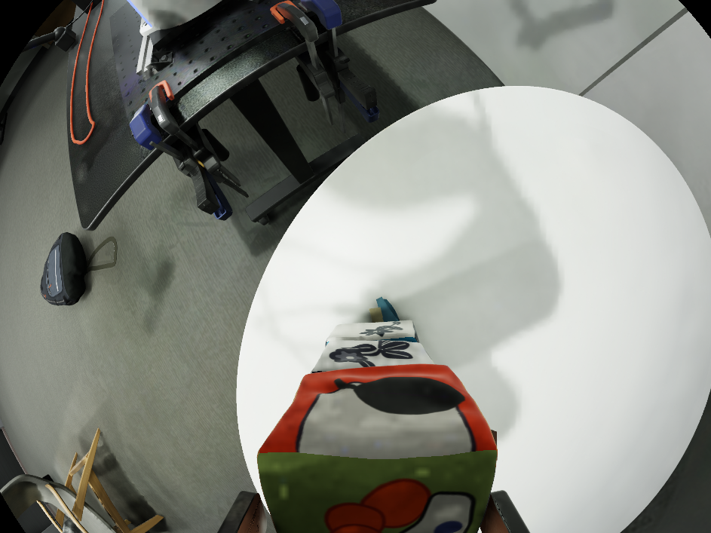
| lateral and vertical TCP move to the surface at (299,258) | 8cm left and 10cm up. |
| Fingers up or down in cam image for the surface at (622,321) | Up. |
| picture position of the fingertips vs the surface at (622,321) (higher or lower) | Lower. |
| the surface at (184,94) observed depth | 25cm. |
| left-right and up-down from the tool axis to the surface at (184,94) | 23cm left and 31cm up. |
